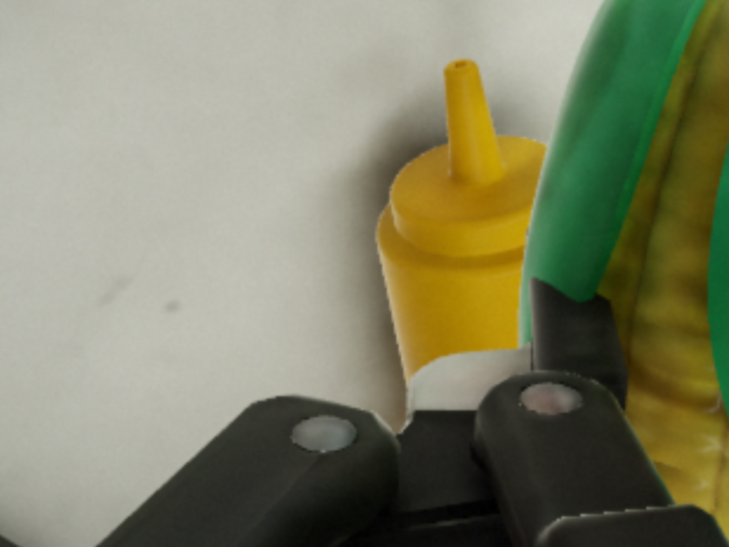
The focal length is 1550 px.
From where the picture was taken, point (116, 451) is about 10.9 inches away.
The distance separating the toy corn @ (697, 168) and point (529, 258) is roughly 0.9 inches.
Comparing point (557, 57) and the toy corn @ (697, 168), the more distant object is point (557, 57).
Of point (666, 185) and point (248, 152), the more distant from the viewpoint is point (248, 152).
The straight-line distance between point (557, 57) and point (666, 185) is 4.8 inches.
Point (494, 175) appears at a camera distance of 9.5 inches.
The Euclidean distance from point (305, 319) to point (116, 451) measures 1.6 inches.
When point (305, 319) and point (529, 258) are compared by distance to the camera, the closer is point (529, 258).
